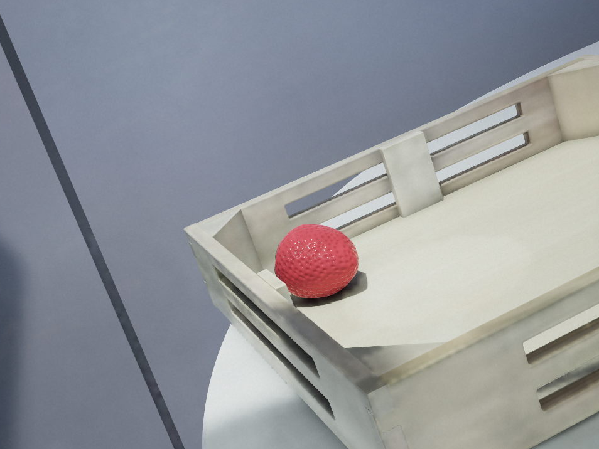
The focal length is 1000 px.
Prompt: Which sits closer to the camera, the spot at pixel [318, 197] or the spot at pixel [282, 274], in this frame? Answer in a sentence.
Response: The spot at pixel [282, 274] is nearer.

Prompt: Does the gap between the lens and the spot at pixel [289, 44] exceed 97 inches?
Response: nope

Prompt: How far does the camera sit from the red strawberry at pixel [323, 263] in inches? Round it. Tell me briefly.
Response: 21 inches, roughly.

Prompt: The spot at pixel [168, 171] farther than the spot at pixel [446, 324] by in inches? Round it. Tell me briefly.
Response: 32 inches, approximately.

